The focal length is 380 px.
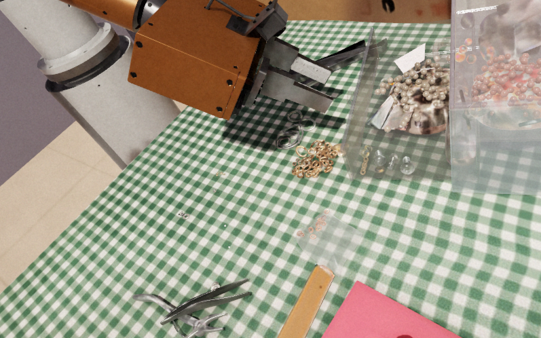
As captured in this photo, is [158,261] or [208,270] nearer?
[208,270]

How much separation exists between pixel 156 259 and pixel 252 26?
9.13 inches

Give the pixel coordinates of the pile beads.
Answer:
(410, 103)

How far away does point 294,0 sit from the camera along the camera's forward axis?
3.608ft

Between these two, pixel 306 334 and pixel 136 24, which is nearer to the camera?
pixel 306 334

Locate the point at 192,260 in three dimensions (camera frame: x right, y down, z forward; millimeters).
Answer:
(-71, 83, 352)

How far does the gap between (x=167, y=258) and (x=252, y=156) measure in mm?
135

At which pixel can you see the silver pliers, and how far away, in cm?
(198, 331), 29.8 cm

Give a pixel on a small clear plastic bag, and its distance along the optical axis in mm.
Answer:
(339, 237), 306 mm

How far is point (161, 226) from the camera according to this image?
1.298ft

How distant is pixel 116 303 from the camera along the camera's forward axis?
35.2cm

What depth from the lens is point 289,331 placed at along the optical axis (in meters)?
0.276

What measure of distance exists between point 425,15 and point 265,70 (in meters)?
0.779

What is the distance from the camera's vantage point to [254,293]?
308 millimetres

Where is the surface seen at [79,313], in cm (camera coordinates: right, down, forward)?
(-17.4, 13.1, 36.1)

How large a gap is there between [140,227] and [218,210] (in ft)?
0.297

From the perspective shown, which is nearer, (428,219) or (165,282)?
(428,219)

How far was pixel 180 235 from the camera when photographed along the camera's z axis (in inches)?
14.90

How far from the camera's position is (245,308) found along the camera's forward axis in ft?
0.994

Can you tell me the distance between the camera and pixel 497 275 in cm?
25.0
